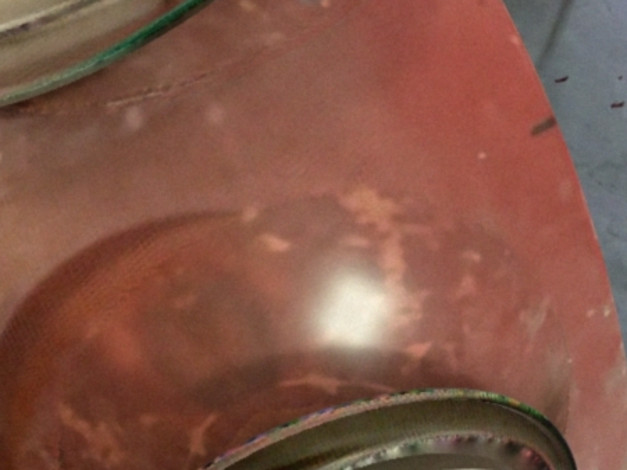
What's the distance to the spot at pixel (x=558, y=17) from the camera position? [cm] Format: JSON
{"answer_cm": 44.9}

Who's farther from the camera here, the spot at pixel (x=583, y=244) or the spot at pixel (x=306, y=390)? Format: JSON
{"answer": "spot at pixel (x=583, y=244)"}

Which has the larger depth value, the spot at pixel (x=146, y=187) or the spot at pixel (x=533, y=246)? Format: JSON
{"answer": "spot at pixel (x=533, y=246)"}

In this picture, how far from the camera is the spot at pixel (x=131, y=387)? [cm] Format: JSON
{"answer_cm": 11.4}

